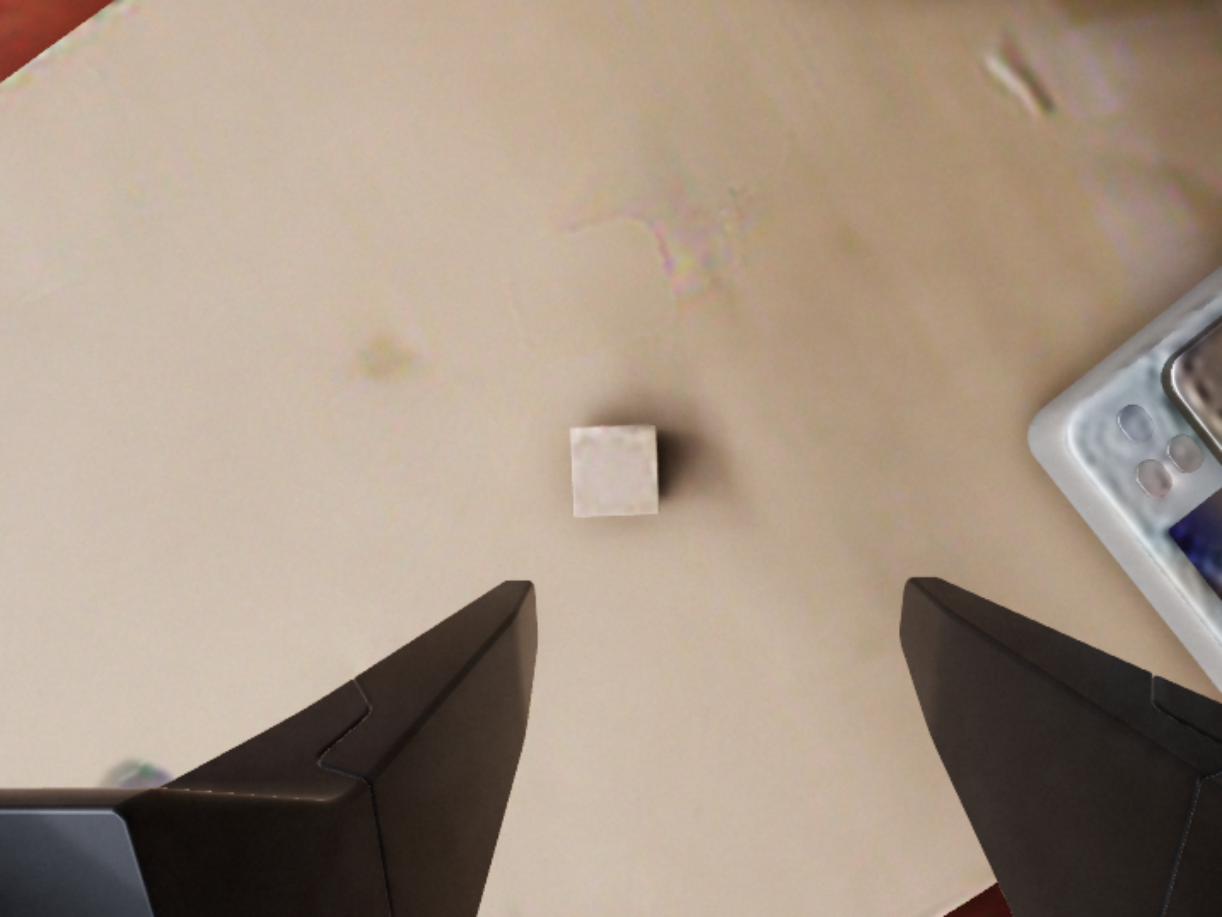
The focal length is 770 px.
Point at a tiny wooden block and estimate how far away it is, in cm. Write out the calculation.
Pixel: (615, 489)
Opposite edges: (613, 425), (616, 515)
Span in pixels = sqrt((616 - 613)^2 + (515 - 425)^2) = 90 px
Actual span ≈ 1.9 cm
Distance from the camera = focal length * actual span / span in pixels = 770 * 1.9 / 90 = 16.3 cm
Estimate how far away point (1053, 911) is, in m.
0.074
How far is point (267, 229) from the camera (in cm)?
17.9
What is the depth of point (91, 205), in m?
0.179
